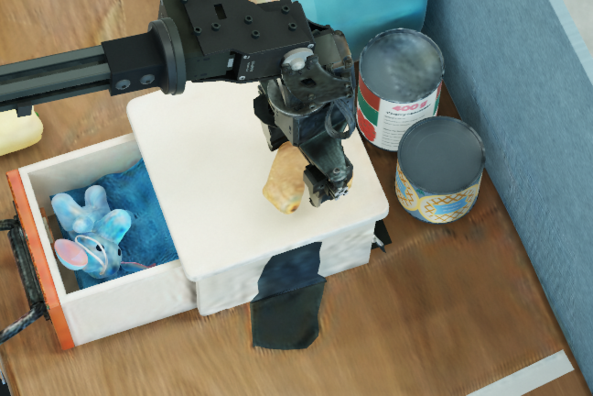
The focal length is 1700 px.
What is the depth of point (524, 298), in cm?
126.2
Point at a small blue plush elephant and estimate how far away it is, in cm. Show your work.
Location: (93, 252)
Edges: (88, 187), (109, 275)
Size in the image = sqrt((109 - 88)**2 + (275 - 187)**2) = 90 px
Real size ~ 6.9 cm
Distance from the camera = focal length * real size / size in the image = 1700 * 6.9 / 90 = 130.3 cm
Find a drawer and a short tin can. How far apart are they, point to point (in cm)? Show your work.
Drawer: pixel (81, 169), depth ~ 124.9 cm
Short tin can: pixel (442, 170), depth ~ 125.3 cm
Difference across the image ~ 26.5 cm
Depth difference = 125.3 - 124.9 = 0.4 cm
Total distance = sqrt(difference across the image**2 + depth difference**2) = sqrt(26.5**2 + 0.4**2) = 26.5 cm
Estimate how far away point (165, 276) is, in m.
1.198
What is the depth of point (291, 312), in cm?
126.4
